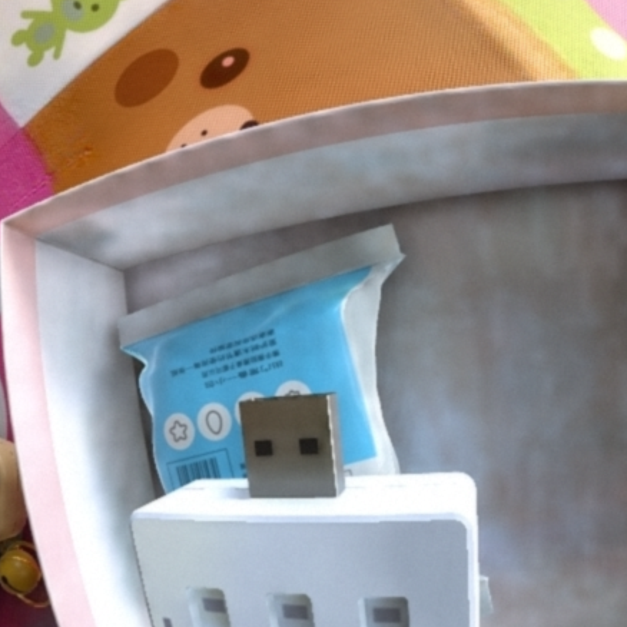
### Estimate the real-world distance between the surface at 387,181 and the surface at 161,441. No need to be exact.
10 cm

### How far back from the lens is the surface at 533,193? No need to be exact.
16 cm

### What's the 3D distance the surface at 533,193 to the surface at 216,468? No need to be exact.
13 cm

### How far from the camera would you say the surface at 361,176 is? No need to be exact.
15 cm

